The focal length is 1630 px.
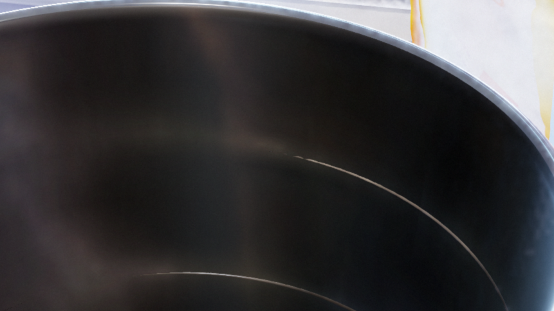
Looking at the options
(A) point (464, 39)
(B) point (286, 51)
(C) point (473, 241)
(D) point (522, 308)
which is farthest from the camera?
(A) point (464, 39)

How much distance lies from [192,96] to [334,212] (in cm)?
7.1

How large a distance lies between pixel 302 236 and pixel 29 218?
0.107 metres

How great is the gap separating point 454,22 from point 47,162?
424 millimetres

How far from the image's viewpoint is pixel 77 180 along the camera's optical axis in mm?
637

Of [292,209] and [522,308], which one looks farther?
[292,209]

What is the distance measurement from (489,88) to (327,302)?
0.416ft

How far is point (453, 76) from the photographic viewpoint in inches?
22.45

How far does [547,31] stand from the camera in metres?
0.922

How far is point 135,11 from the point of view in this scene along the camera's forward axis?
0.615 meters

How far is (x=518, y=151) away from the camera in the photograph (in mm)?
540

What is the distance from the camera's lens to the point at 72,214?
0.642 m

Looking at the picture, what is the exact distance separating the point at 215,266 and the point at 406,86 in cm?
12.1

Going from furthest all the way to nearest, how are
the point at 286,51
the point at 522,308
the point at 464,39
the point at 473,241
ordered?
the point at 464,39 → the point at 286,51 → the point at 473,241 → the point at 522,308

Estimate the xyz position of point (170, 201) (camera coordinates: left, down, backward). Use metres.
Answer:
(0.042, 0.018, -0.646)

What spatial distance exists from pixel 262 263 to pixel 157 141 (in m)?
0.065

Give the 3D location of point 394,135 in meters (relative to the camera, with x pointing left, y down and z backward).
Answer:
(-0.043, -0.007, -0.597)

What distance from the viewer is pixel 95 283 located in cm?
65.6

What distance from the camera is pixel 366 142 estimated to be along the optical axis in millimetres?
607

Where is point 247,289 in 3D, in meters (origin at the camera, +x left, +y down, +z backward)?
(0.012, 0.054, -0.656)

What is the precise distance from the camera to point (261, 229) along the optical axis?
644 mm

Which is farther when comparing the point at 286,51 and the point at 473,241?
the point at 286,51

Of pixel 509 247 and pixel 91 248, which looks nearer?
pixel 509 247
